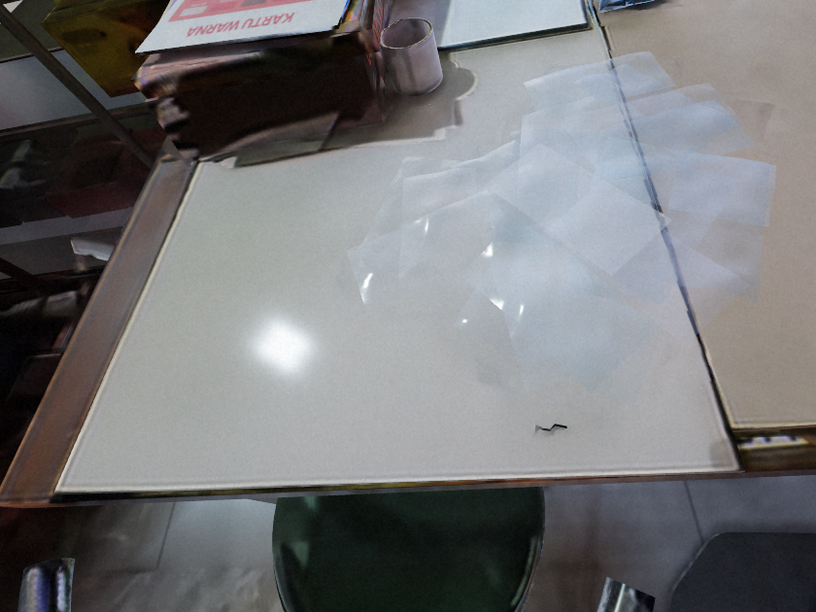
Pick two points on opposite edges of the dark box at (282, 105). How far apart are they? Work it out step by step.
Real span ≈ 25.0 cm
Opposite edges: (166, 132), (384, 83)
Apparent span = sqrt((384 - 166)^2 + (132 - 83)^2) = 223 px
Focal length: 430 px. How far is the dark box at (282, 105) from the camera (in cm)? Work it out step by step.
Distance = focal length * real span / apparent span = 430 * 25.0 / 223 = 48.2 cm
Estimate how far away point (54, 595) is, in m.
0.34
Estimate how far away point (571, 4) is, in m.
0.53
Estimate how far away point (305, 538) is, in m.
0.54
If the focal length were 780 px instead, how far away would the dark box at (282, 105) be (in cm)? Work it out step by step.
Distance = focal length * real span / apparent span = 780 * 25.0 / 223 = 87.4 cm
